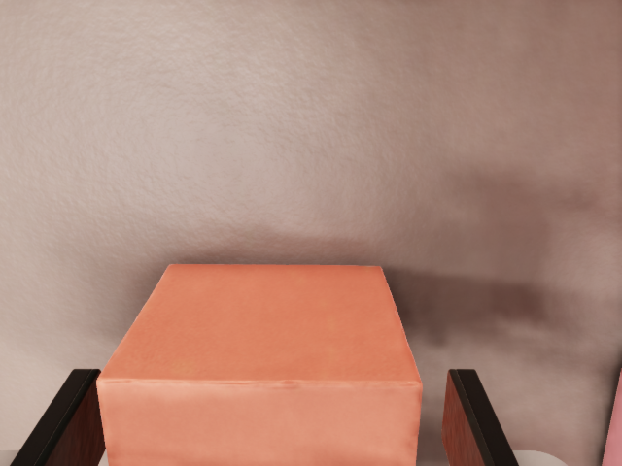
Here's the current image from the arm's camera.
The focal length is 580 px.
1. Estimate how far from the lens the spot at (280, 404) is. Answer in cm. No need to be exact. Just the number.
11
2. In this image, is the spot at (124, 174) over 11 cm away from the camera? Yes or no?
yes
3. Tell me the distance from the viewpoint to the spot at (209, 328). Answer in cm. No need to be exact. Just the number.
13
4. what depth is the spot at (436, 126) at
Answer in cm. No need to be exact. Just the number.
15
